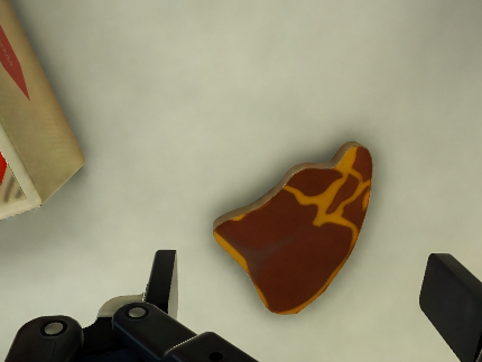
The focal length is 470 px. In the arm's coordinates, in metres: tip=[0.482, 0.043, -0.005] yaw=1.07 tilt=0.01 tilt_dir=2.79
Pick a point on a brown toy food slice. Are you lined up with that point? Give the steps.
Brown toy food slice: at (302, 235)
Where the gripper would land: (276, 211)
Offset right in the picture ≈ 0.013 m
Offset up in the picture ≈ -0.012 m
Picture right, in the arm's axes = (cos(yaw), sin(yaw)) = (cos(1.07), sin(1.07)) = (0.480, 0.877)
Picture up, in the arm's axes = (-sin(yaw), cos(yaw)) = (-0.877, 0.480)
Move = offset right * picture right + offset up * picture up = 0.013 * (0.480, 0.877) + (-0.012) * (-0.877, 0.480) = (0.017, 0.006) m
Goal = tip + move = (0.482, 0.043) + (0.017, 0.006) = (0.499, 0.049) m
Distance to move = sqrt(0.017^2 + 0.006^2) = 0.018 m
Lined up (within 0.02 m)? 0.018 < 0.02, so yes
